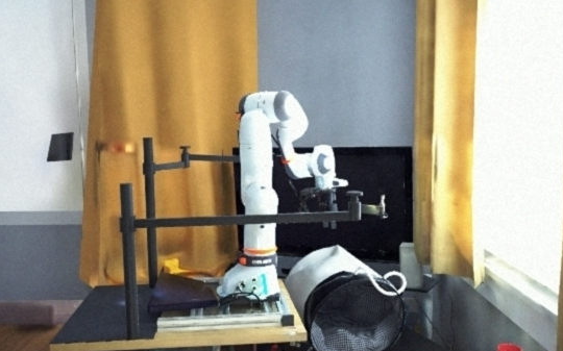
What's the length of the vector from the fabric container at (338, 303) to the surface at (109, 32)?
Answer: 2.07 meters
Looking at this photo, is the dark slab at (164, 296) farther from the camera than the fabric container at (338, 303)? Answer yes or no.
Answer: no
Quick check: how far is the surface at (84, 255) from the surface at (90, 201)?
Answer: 0.36 meters
Say the depth of the surface at (109, 32).
Answer: 3.23 meters
How much farther off is the surface at (108, 230) than the surface at (310, 350)?
Answer: 1.22 meters
I'm trying to figure out if the surface at (84, 255) or the surface at (158, 283) is closer to the camera. Which?
Answer: the surface at (158, 283)
Under 2.1 meters from the camera, the surface at (90, 201)? Answer yes or no.
Answer: no
